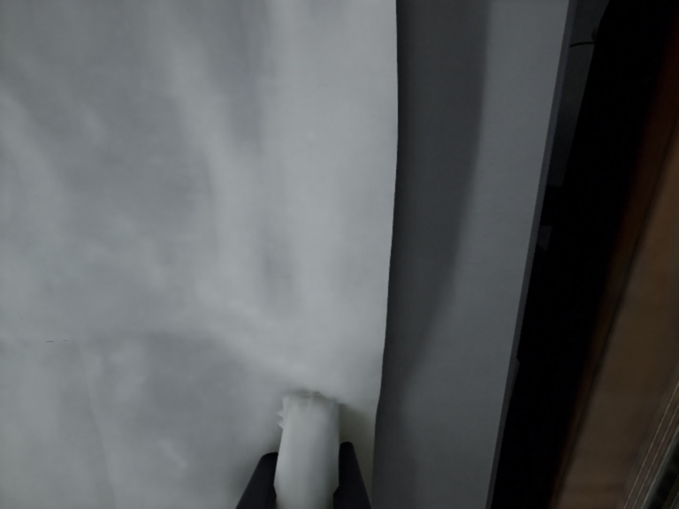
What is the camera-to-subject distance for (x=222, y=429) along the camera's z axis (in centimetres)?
6.3

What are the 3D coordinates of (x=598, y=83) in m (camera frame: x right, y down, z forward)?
(0.142, -0.093, 0.218)

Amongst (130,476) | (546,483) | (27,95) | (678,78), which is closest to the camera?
(27,95)

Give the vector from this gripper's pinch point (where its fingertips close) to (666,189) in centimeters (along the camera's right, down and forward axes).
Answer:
(13.9, -6.5, 9.2)

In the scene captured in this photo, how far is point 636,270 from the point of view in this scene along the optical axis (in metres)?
0.178

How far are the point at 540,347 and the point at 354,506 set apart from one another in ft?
0.834

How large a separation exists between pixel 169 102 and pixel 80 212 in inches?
0.64

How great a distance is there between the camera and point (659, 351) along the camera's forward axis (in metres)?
0.193

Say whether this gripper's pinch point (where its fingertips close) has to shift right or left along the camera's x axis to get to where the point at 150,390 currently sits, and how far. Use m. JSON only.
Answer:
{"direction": "left", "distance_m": 0.023}

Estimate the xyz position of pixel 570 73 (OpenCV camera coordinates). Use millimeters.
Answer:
(486, -380, 840)

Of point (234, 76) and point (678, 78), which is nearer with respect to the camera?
point (234, 76)

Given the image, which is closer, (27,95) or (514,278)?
(27,95)

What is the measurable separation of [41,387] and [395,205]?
5.7 cm

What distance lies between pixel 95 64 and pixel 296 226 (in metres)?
0.025

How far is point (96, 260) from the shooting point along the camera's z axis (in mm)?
48

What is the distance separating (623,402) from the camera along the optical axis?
205 millimetres

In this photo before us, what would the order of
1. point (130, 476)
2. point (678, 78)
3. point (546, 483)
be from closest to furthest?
point (130, 476), point (678, 78), point (546, 483)

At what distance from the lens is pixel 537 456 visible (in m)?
0.259

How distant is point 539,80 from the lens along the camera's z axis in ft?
0.182

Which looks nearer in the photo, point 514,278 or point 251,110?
point 251,110

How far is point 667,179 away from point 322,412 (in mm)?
179

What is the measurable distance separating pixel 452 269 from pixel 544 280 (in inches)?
9.33

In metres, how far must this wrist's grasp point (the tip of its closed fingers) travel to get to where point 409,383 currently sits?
0.022

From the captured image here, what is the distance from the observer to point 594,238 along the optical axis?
20.9 cm

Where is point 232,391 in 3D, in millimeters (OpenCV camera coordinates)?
(-17, 21, 62)

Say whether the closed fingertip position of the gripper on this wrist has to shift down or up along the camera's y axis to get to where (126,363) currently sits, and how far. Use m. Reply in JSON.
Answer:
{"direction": "up", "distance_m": 0.022}

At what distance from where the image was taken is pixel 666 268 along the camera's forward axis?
0.582ft
